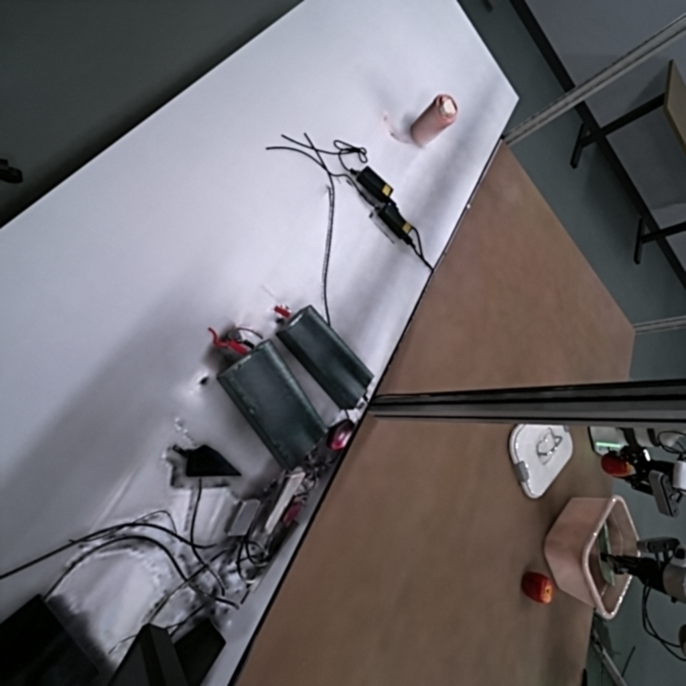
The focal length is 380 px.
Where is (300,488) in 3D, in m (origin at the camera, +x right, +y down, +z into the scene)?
(-0.090, 0.306, 0.807)

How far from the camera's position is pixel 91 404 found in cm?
63.0

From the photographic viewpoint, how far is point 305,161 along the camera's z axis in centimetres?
94.4

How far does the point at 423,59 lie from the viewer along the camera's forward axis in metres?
1.274

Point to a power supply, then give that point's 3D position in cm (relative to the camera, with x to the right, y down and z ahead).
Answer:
(305,325), at (-8.0, -3.7, 80.7)

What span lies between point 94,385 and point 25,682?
0.413 metres

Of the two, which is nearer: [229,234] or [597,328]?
[229,234]

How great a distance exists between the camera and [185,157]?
0.780m

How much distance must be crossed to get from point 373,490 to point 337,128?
36.70 inches

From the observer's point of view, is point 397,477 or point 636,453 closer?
point 397,477

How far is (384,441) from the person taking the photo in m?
0.943

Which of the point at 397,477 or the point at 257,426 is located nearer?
the point at 257,426

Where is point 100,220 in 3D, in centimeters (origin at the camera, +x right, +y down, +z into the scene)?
(-42.9, -21.7, 67.9)

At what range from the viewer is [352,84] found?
3.529 feet

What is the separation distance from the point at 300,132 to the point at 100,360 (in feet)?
2.298

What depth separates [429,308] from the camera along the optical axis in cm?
110.4

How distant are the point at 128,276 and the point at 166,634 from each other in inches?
21.81

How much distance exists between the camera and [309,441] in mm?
772
